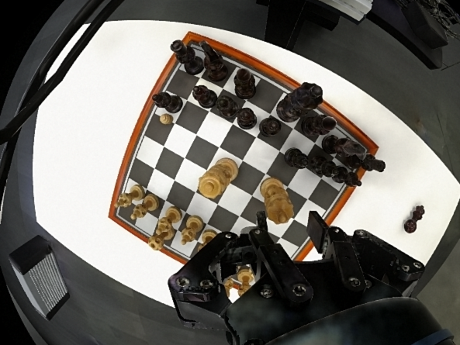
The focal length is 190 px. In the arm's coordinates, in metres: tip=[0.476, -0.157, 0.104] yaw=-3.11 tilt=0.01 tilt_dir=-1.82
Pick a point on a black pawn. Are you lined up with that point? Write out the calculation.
Black pawn: pixel (226, 105)
Spot straight below the gripper: (276, 200)
Gap right in the image ~ -0.061 m
Gap up in the image ~ 0.110 m
Image right, in the arm's axes = (cos(yaw), sin(yaw)) = (cos(-3.11), sin(-3.11)) = (-1.000, -0.032)
Image up, in the arm's axes = (-sin(yaw), cos(yaw)) = (0.032, -1.000)
Move = gap right * image right + gap up * image up = -0.061 * (-1.000, -0.032) + 0.110 * (0.032, -1.000) = (0.065, -0.108) m
Goal = tip + move = (0.476, -0.157) + (0.065, -0.108) = (0.541, -0.265) m
Distance to move = sqrt(0.065**2 + (-0.108)**2) = 0.126 m
Lined up (within 0.02 m)? 0.126 >= 0.02, so no
